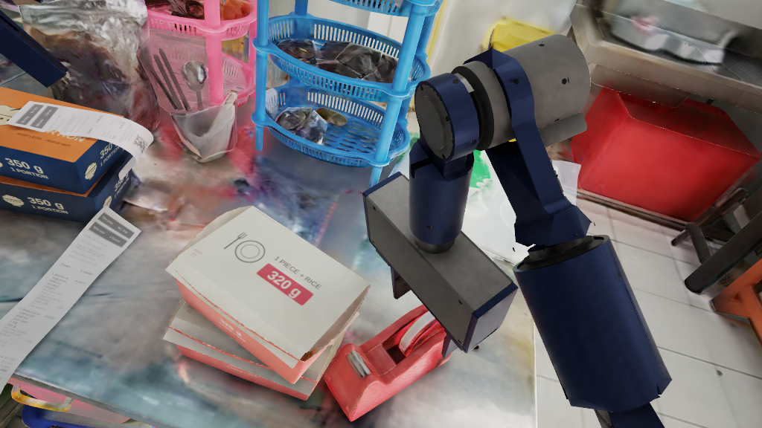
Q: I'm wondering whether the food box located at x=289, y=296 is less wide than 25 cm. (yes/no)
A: Yes
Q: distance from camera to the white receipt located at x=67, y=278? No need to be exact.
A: 56 cm
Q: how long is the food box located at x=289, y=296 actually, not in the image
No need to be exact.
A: 19 cm
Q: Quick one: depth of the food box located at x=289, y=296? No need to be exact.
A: 45 cm
